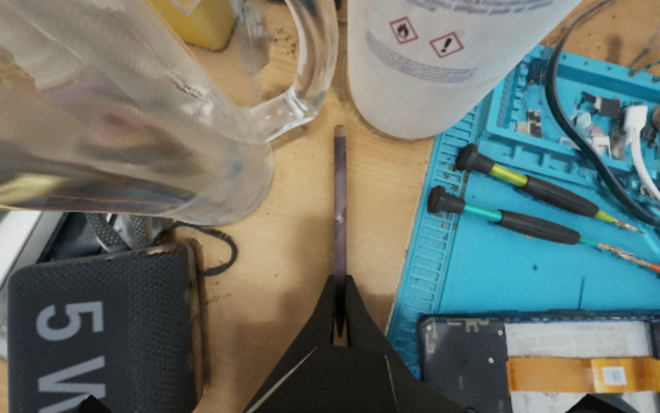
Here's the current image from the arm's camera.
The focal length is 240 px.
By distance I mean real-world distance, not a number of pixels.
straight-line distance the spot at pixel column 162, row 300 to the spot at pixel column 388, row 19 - 152 mm
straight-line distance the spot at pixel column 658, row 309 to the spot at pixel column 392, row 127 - 197 mm
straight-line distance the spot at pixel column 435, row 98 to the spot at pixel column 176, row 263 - 149 mm
